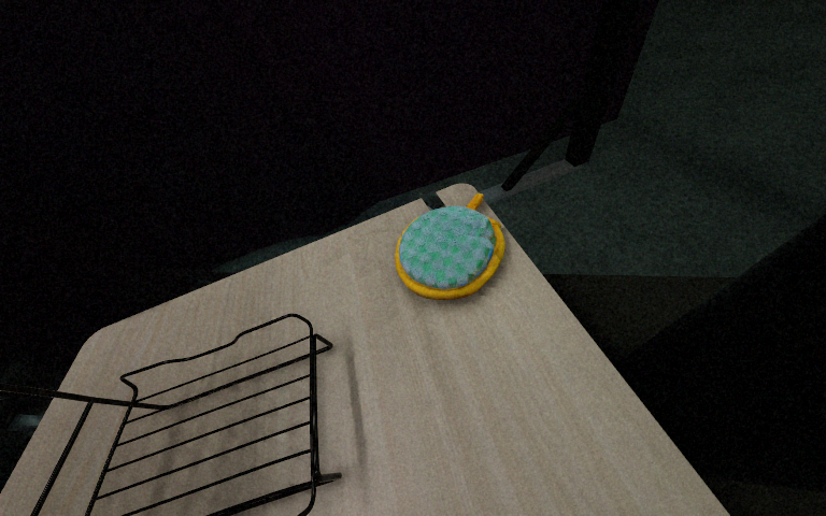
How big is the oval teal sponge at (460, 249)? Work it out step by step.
True span ≈ 11.9 cm
Edges: (398, 272), (502, 234)
Apparent span = √((502 - 398)² + (272 - 234)²) = 111 px
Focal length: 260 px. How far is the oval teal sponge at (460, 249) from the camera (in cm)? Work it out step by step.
Distance from the camera = focal length · true span / apparent span = 260 · 11.9 / 111 = 27.9 cm
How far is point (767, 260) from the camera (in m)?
0.197
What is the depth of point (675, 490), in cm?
15.6
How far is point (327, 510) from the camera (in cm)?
19.2
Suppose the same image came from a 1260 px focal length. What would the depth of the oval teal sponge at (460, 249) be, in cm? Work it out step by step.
Distance from the camera = focal length · true span / apparent span = 1260 · 11.9 / 111 = 135.1 cm
